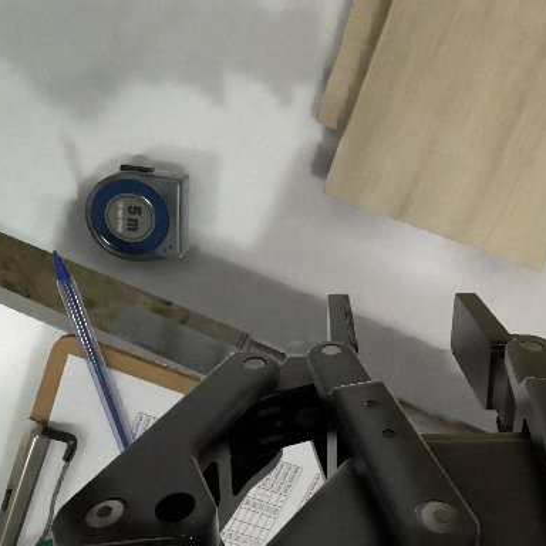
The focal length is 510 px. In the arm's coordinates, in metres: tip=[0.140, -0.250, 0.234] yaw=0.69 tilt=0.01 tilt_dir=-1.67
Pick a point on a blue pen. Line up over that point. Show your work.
Blue pen: at (73, 293)
Where the gripper would land: (356, 201)
Offset right in the picture ≈ -0.144 m
Offset up in the picture ≈ -0.020 m
Picture right, in the arm's axes = (cos(yaw), sin(yaw)) = (cos(0.69), sin(0.69)) = (0.771, 0.637)
Picture up, in the arm's axes = (-sin(yaw), cos(yaw)) = (-0.637, 0.771)
Move = offset right × picture right + offset up × picture up = -0.144 × (0.771, 0.637) + (-0.020) × (-0.637, 0.771) = (-0.098, -0.107) m
New position = tip + move = (0.140, -0.250) + (-0.098, -0.107) = (0.042, -0.357) m
Length of the move = √((-0.098)² + (-0.107)²) = 0.145 m
Already lined up (within 0.02 m)? 0.145 ≥ 0.02, so no
